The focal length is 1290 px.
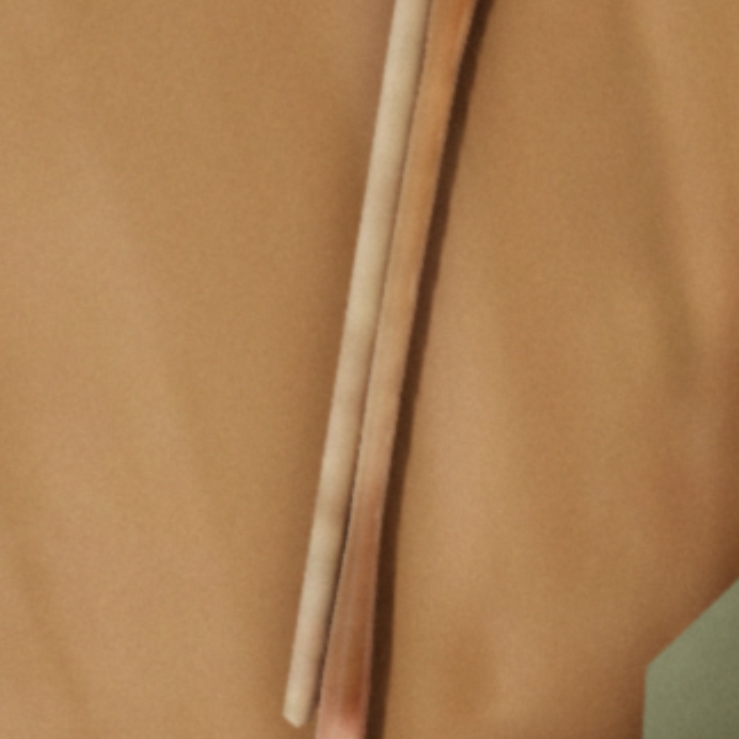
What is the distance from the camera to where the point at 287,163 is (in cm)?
9.3

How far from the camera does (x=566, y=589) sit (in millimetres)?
102

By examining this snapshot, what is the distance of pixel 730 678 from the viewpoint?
0.337 feet

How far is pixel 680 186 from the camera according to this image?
96mm

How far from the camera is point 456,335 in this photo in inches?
3.81

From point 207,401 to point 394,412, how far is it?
14mm

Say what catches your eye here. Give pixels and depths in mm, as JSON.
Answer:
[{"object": "thin reddish-brown stick", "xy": [353, 653], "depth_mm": 97}, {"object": "thin beige stick", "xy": [362, 316], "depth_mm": 93}]

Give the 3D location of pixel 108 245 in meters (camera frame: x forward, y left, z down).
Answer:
(0.093, 0.019, -0.009)

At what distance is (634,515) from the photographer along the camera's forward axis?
0.332 ft

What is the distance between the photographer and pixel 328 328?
96mm

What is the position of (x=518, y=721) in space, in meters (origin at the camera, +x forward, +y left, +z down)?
(0.104, -0.012, 0.028)

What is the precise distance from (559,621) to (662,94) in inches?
1.56

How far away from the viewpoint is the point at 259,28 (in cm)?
9.1

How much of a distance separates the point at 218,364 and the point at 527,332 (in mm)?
23
